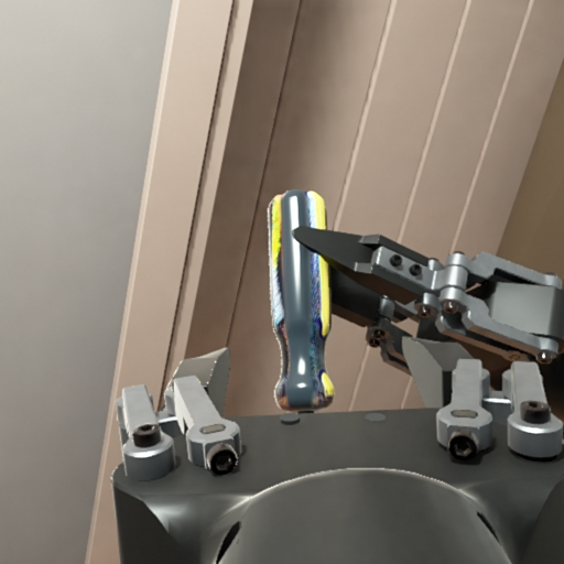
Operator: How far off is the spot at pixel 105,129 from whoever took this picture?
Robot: 31.4 centimetres
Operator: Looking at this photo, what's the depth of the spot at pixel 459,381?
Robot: 13.7 centimetres
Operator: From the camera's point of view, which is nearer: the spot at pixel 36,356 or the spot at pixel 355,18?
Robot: The spot at pixel 36,356
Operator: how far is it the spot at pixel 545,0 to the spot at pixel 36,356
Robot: 58.9 centimetres
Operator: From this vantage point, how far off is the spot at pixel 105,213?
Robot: 33.1 centimetres
